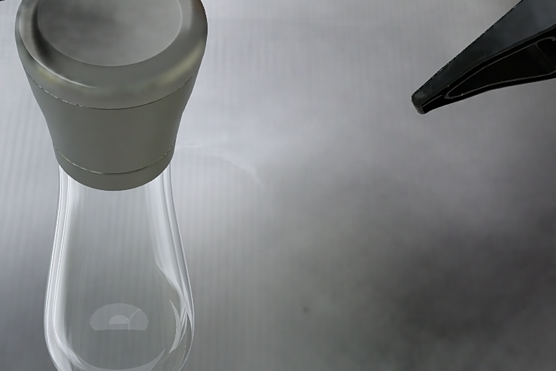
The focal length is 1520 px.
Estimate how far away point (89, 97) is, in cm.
48.6
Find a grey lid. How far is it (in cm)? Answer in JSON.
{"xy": [131, 10], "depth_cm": 50.4}
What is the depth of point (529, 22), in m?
0.61
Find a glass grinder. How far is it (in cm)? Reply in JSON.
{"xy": [102, 300], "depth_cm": 57.8}
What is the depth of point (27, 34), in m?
0.50
